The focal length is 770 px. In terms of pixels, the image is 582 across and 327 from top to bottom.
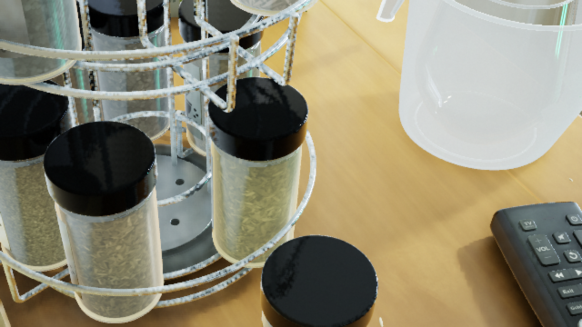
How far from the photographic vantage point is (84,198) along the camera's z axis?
0.978 ft

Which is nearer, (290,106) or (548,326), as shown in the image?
(290,106)

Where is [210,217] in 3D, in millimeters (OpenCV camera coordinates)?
(-44, 30, 421)

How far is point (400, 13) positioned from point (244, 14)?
240mm

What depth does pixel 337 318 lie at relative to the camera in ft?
0.92

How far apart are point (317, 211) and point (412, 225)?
0.180 feet

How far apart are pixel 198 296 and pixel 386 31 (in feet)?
0.96

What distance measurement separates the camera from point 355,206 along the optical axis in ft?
1.47

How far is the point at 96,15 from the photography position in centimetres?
39.0

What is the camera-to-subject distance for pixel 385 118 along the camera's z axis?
50.7 cm

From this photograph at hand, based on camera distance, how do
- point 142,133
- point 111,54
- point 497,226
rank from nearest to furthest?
point 111,54 → point 142,133 → point 497,226

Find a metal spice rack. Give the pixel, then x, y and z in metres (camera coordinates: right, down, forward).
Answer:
(185, 232), at (-0.057, 0.037, 0.412)

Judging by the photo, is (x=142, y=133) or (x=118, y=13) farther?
(x=118, y=13)

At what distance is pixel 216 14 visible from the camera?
0.39m

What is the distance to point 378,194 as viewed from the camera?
455 mm

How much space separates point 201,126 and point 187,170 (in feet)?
0.12

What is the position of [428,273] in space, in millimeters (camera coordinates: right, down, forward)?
(74, 60, 413)

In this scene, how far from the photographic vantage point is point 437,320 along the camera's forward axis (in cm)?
39.2
